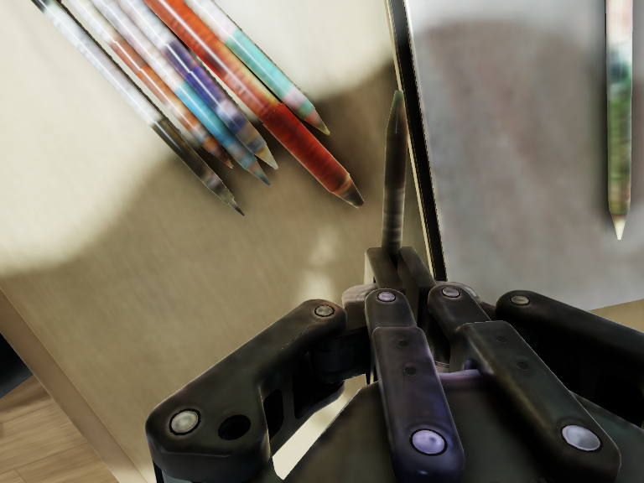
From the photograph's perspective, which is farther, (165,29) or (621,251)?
(621,251)

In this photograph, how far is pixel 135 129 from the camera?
8.35 inches

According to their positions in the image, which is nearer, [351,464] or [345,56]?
[351,464]

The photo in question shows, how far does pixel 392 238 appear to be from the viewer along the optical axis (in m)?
0.161

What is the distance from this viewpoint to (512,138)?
0.640ft

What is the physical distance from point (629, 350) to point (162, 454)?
10.3 centimetres

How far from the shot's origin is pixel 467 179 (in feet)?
0.661

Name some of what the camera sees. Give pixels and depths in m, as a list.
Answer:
- dark pencil (393, 243): 0.162 m
- red pen (279, 121): 0.199 m
- multicoloured pencil (615, 15): 0.172 m
- teal-white pencil (217, 27): 0.189 m
- black-white pen (195, 163): 0.211 m
- blue pencil (230, 142): 0.207 m

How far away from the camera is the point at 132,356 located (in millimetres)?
258

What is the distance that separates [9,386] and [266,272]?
244 millimetres

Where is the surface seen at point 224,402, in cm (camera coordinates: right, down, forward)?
(-1.9, 3.2, 8.8)

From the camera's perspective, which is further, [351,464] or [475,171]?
[475,171]

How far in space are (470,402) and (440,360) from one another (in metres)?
0.041

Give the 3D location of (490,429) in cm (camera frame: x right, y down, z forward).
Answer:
(3.2, 3.5, 8.3)

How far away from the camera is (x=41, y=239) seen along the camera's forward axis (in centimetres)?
23.1

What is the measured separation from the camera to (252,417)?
0.276ft

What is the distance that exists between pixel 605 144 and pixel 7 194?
0.940 ft

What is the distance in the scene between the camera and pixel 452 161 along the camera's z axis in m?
0.198
